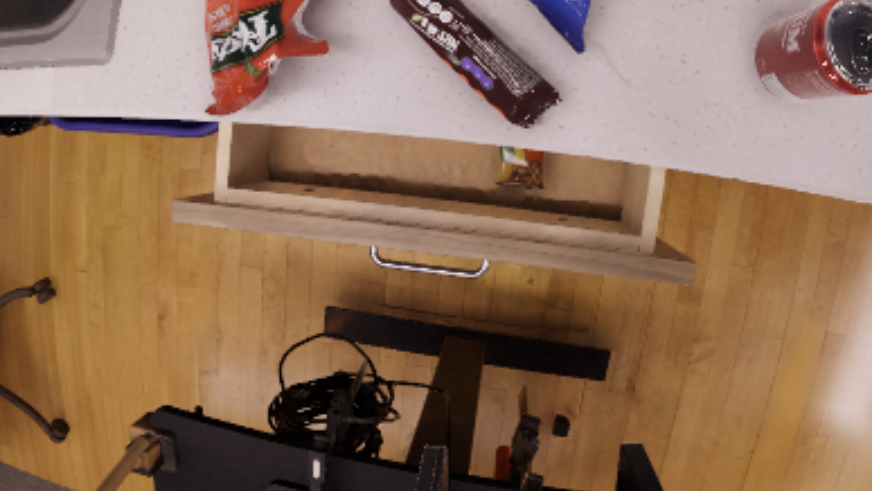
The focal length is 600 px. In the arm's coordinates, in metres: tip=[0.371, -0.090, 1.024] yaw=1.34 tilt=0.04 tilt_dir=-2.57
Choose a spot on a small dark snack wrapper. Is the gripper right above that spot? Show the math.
Small dark snack wrapper: at (472, 57)
Going straight down, the gripper lands at: (512, 195)
Error right in the picture ~ -0.030 m
Error up in the picture ~ 0.158 m
Picture right, in the arm's axes = (cos(yaw), sin(yaw)) = (cos(1.34), sin(1.34)) = (0.229, 0.973)
Picture up, in the arm's axes = (-sin(yaw), cos(yaw)) = (-0.973, 0.229)
Move = error right * picture right + error up * picture up = -0.030 * (0.229, 0.973) + 0.158 * (-0.973, 0.229) = (-0.161, 0.007) m
Goal = tip + move = (0.371, -0.090) + (-0.161, 0.007) = (0.210, -0.083) m
Length of the move = sqrt((-0.161)**2 + 0.007**2) = 0.161 m
Lined up (within 0.02 m)? 0.161 >= 0.02, so no
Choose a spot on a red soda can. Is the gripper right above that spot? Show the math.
Red soda can: at (868, 39)
Going straight down, the gripper lands at: (512, 195)
Error right in the picture ~ 0.191 m
Error up in the picture ~ 0.169 m
Picture right, in the arm's axes = (cos(yaw), sin(yaw)) = (cos(1.34), sin(1.34)) = (0.229, 0.973)
Picture up, in the arm's axes = (-sin(yaw), cos(yaw)) = (-0.973, 0.229)
Move = error right * picture right + error up * picture up = 0.191 * (0.229, 0.973) + 0.169 * (-0.973, 0.229) = (-0.121, 0.225) m
Goal = tip + move = (0.371, -0.090) + (-0.121, 0.225) = (0.250, 0.135) m
Length of the move = sqrt((-0.121)**2 + 0.225**2) = 0.255 m
Lined up (within 0.02 m)? 0.255 >= 0.02, so no
